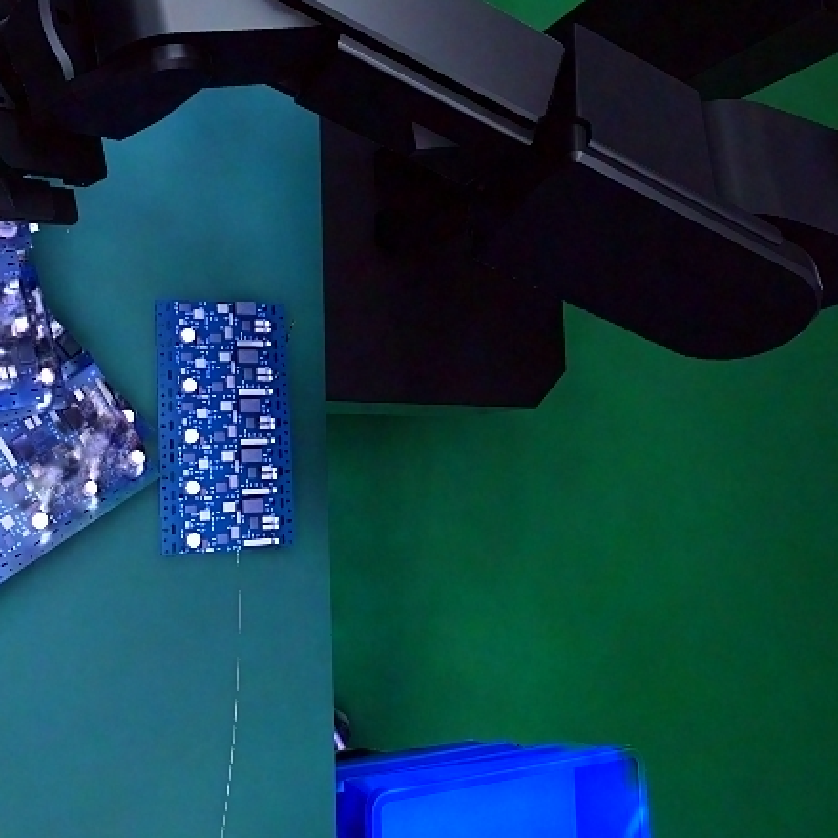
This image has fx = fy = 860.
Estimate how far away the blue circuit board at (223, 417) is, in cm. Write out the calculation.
True span ≈ 18.8 cm
Opposite edges: (221, 301), (227, 551)
Apparent span = sqrt((227 - 221)^2 + (551 - 301)^2) = 250 px
Depth = focal length * true span / apparent span = 860 * 18.8 / 250 = 64.7 cm
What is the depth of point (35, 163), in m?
0.41
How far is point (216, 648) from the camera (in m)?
0.63
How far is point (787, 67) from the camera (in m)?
0.73
